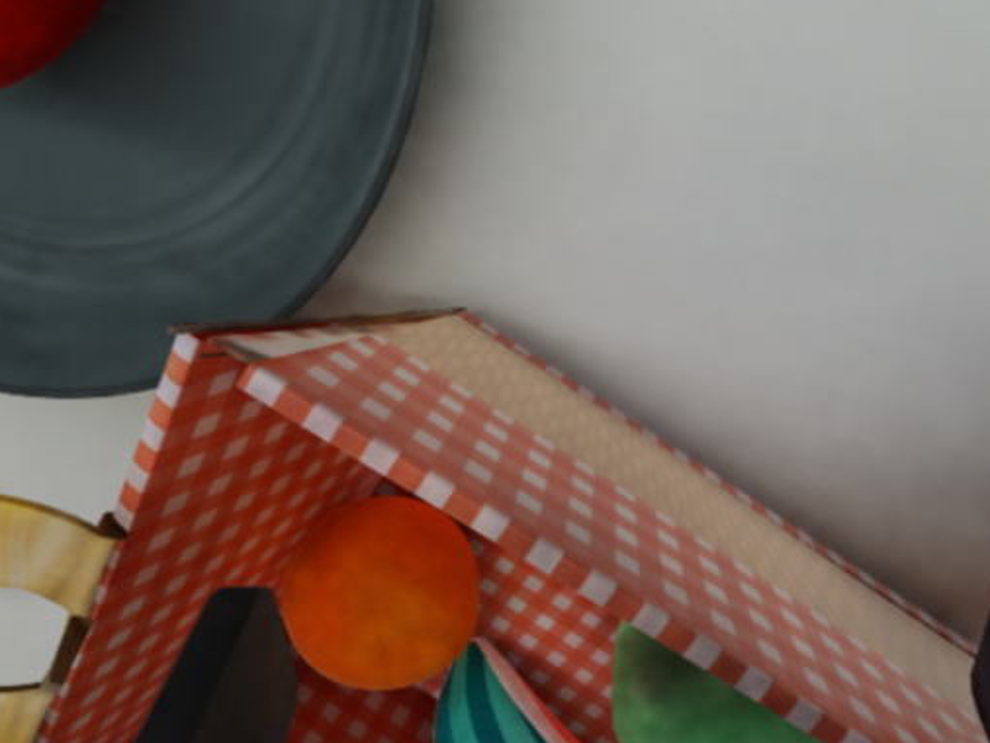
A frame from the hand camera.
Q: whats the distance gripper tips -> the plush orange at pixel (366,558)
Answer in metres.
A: 0.134 metres
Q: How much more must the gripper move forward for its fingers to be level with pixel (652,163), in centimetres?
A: 12.2 centimetres
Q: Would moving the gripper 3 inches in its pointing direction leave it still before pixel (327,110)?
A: Yes
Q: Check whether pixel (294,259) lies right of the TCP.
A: No
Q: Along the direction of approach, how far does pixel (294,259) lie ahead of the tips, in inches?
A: 4.6 inches
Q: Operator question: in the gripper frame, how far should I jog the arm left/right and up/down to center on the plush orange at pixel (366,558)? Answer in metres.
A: 0.068 metres left, then 0.082 metres down
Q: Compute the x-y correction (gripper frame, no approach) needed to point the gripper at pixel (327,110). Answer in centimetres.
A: 7.5 centimetres left, then 2.5 centimetres up
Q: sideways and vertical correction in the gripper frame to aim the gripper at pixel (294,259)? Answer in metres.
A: 0.085 metres left, then 0.010 metres down
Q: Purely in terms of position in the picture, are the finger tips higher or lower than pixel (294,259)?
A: Lower
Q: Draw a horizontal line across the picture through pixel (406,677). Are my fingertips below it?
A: No
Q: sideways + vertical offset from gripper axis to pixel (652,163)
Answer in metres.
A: 0.008 metres right, then 0.014 metres up
